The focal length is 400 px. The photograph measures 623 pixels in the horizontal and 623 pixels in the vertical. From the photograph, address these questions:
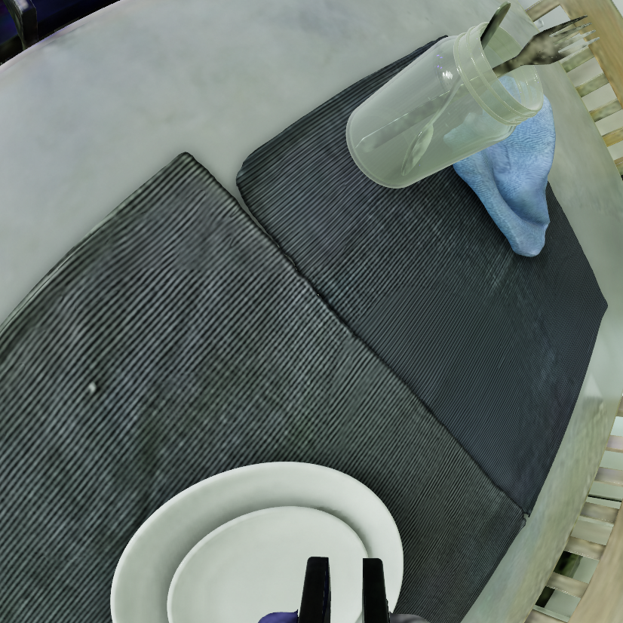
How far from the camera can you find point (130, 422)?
0.202 meters

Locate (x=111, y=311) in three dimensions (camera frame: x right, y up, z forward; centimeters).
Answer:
(-11.0, -0.1, 20.2)

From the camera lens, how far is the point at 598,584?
14.78 inches

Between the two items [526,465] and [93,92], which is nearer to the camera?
[93,92]

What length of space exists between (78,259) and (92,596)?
0.650 feet

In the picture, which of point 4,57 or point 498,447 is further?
point 498,447

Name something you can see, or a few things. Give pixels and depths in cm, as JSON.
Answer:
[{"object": "wooden chair", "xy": [621, 560], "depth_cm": 37.6}, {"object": "glass jar", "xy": [464, 106], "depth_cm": 18.8}, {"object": "fork", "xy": [532, 53], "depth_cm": 18.5}]

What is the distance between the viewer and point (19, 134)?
18.0 cm

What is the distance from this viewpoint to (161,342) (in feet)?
0.703

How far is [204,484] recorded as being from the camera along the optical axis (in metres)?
0.193

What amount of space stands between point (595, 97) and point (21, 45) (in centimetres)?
165.2

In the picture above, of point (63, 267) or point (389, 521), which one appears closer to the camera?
point (63, 267)

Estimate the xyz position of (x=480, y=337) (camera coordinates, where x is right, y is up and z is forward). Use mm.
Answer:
(147, -24, 330)

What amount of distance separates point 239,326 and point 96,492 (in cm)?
13.0

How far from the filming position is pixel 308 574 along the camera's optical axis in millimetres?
110

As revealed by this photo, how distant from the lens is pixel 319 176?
0.269m

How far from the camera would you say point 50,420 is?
0.595ft

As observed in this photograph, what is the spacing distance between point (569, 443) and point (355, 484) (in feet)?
1.107
